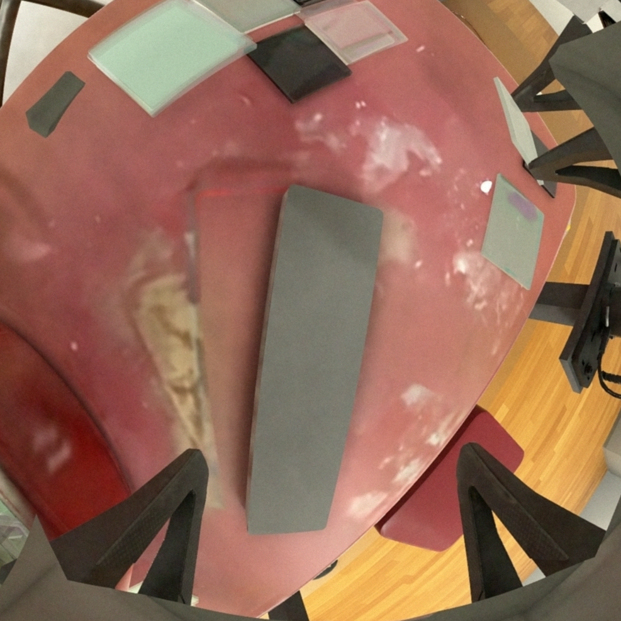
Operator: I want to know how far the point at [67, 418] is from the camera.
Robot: 12.6cm
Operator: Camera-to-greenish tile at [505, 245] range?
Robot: 20.2cm
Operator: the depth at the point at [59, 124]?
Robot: 12.0cm
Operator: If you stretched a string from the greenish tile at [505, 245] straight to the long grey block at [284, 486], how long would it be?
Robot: 23.0cm
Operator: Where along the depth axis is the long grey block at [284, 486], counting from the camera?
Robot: 15.8cm
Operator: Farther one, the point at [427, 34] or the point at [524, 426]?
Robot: the point at [524, 426]
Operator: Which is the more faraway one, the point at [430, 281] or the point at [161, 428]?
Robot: the point at [430, 281]
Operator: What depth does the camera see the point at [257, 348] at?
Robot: 16.8cm
